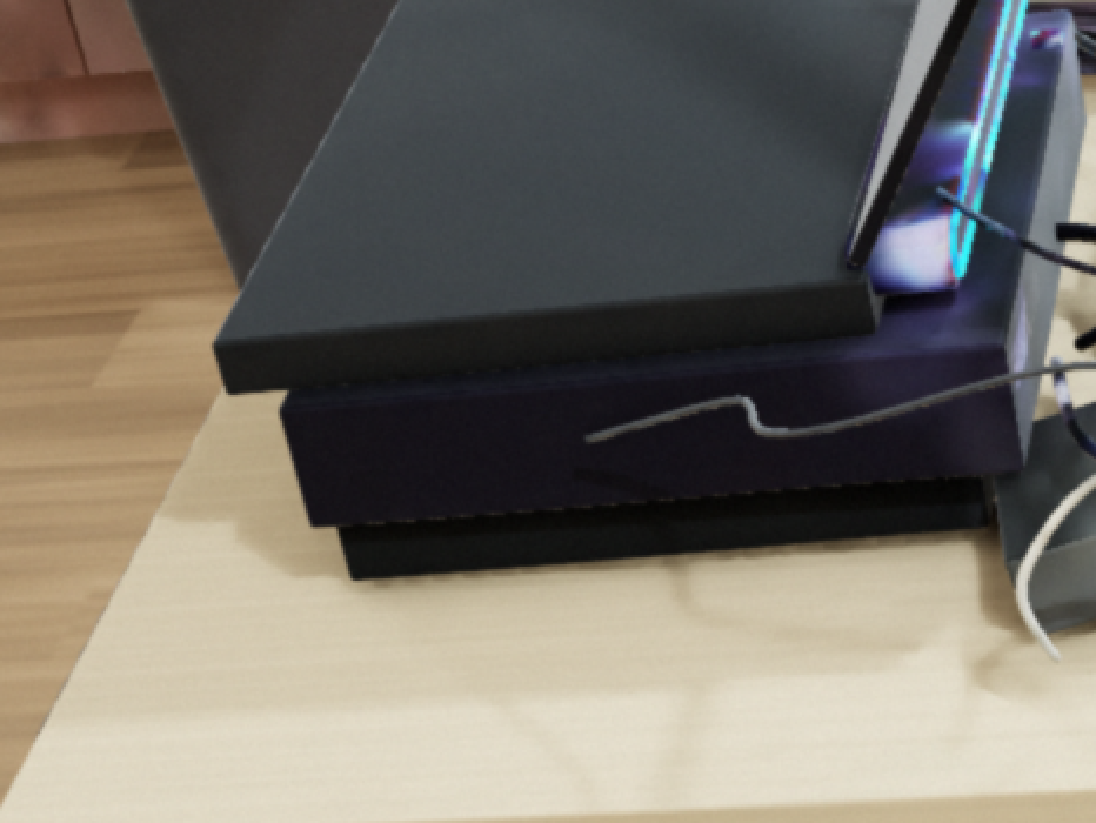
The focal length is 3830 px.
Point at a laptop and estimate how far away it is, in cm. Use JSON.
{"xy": [742, 222], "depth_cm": 167.7}
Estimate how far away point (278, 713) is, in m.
1.660
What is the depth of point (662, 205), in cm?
170.7
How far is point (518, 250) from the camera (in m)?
1.697
